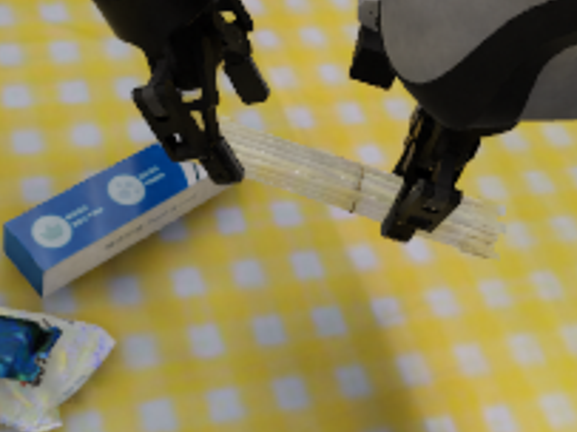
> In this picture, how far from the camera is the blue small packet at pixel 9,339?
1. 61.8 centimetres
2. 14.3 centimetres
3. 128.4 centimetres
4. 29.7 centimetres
1
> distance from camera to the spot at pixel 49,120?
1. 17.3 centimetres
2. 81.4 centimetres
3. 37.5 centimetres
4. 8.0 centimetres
2
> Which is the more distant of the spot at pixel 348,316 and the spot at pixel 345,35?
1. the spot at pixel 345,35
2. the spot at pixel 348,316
1
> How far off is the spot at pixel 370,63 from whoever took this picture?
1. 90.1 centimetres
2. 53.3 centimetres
2
